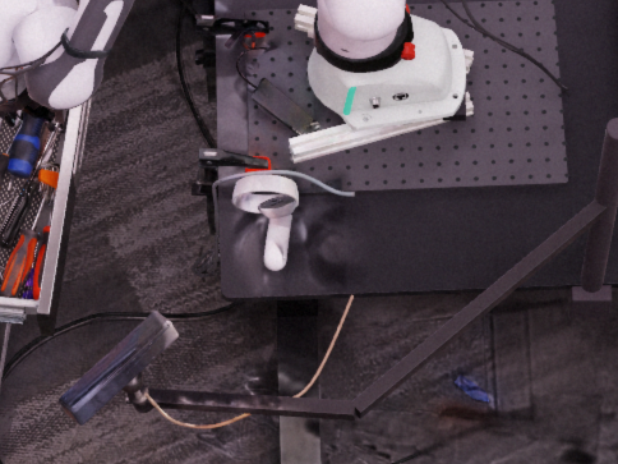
**Question:** Can you tell how far the black screwdriver at (x=26, y=203) is from the camera (m)?
**Answer:** About 4.16 metres.

**Question:** Is the open drawer at (x=50, y=280) out past 2 metres from the camera?
**Answer:** Yes.

**Question:** Do you think the surface at (x=118, y=386) or the surface at (x=82, y=345) is closer to the camera?
**Answer:** The surface at (x=118, y=386).

**Question:** What's the distance to the surface at (x=538, y=386) from the camera position (m)?
**Answer:** About 4.88 metres.

**Question:** How far would I have to move to get from the black screwdriver at (x=26, y=203) to the open drawer at (x=50, y=280) in a straight line (m)?
**Answer:** About 0.14 metres.

**Question:** Estimate the camera's range to the surface at (x=98, y=159). (in m)
**Answer:** About 5.08 metres.

